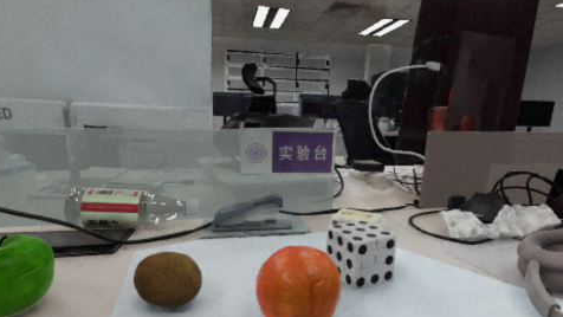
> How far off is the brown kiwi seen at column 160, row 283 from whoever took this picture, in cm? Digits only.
28.2
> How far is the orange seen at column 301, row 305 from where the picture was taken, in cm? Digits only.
23.1
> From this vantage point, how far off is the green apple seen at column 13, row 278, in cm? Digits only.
27.0
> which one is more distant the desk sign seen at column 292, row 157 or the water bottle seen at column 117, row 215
desk sign
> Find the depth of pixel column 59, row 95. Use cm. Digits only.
70.2
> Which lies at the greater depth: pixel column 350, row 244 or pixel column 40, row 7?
pixel column 40, row 7
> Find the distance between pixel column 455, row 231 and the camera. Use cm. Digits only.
49.2
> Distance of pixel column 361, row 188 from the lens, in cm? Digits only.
85.2
